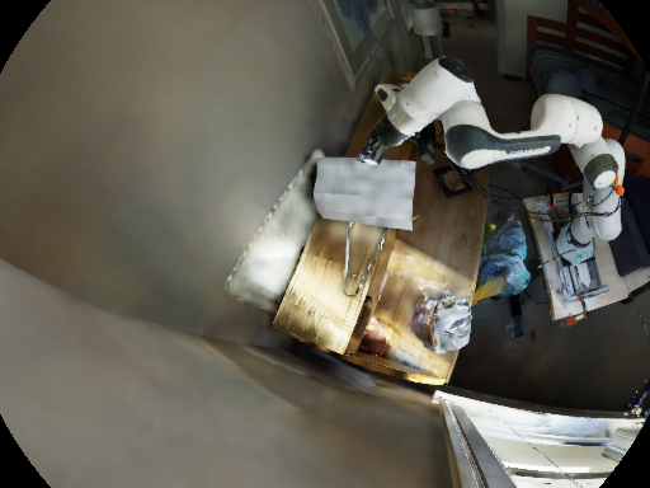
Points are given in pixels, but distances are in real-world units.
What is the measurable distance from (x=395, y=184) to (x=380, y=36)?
1.061 metres

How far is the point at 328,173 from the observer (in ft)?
2.294

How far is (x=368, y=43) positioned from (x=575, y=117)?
102.3 cm

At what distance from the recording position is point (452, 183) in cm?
111.5

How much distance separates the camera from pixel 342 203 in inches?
27.17

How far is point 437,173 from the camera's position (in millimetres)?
1165

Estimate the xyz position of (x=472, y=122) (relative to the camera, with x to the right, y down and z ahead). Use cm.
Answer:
(26.0, -21.3, 35.6)

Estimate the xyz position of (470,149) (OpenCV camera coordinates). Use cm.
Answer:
(24.9, -16.2, 36.3)

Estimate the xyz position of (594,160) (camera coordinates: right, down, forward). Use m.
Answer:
(0.610, -0.188, 0.312)

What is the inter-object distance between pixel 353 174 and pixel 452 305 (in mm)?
594

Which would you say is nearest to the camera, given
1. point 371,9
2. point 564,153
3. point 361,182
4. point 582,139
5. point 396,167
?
point 582,139

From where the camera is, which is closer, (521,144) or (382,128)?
(521,144)

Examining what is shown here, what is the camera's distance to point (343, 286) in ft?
2.202

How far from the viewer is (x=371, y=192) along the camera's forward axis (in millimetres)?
646

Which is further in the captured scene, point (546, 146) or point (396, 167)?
point (396, 167)

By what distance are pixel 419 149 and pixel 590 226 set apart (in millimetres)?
787

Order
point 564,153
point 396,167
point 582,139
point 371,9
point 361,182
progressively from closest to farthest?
point 582,139 → point 396,167 → point 361,182 → point 371,9 → point 564,153

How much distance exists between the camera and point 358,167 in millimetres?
658

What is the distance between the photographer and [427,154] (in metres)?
0.476

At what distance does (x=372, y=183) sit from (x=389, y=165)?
66 millimetres

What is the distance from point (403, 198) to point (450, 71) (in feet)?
1.119

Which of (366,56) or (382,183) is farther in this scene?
(366,56)

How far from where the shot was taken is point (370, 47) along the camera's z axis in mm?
967
